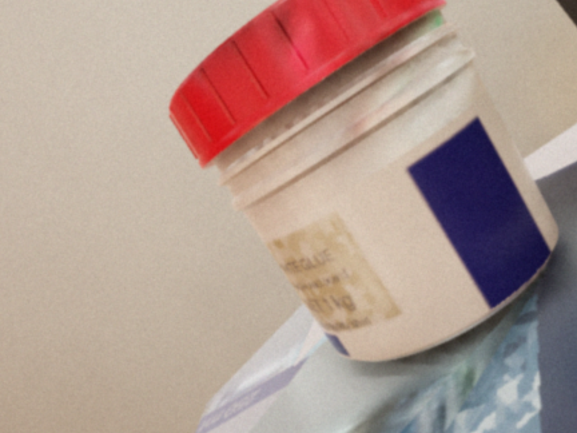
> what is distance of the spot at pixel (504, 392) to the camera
168 millimeters
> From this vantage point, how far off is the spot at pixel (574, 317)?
170 millimeters
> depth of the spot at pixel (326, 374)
240 millimeters
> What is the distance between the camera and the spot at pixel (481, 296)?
178 millimeters
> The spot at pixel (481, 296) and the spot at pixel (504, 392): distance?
32 millimeters
